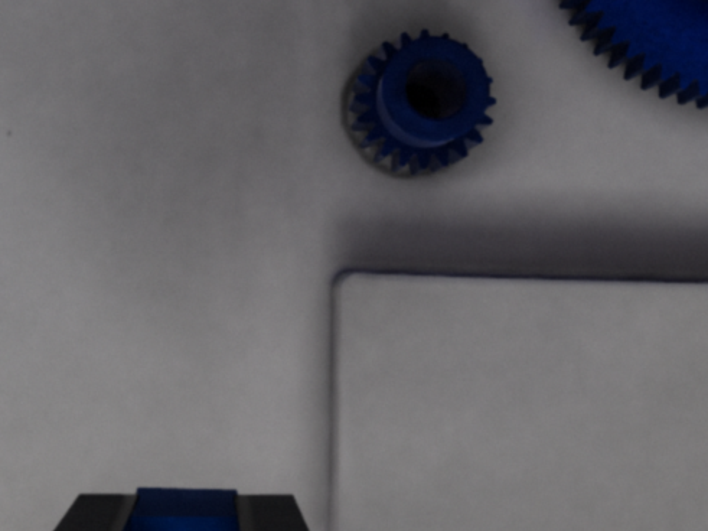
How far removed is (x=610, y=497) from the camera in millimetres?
184

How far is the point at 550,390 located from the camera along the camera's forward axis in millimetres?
183

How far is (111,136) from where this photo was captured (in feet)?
0.624

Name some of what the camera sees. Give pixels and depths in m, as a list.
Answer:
- small blue gear [410,132]: 0.175 m

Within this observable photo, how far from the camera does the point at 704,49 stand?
0.190m

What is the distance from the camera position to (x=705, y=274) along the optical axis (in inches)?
7.86

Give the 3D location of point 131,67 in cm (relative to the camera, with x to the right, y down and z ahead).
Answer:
(-3.7, -3.3, 19.1)

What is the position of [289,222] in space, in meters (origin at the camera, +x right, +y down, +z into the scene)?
(-0.011, -0.007, 0.193)

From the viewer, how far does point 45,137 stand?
0.189m

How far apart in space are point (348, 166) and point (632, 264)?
49mm

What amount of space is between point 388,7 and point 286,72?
0.80 inches

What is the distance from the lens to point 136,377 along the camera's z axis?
19.0 cm

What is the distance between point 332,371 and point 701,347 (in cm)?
5.6

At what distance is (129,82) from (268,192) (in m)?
0.030

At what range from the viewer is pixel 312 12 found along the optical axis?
0.194 metres
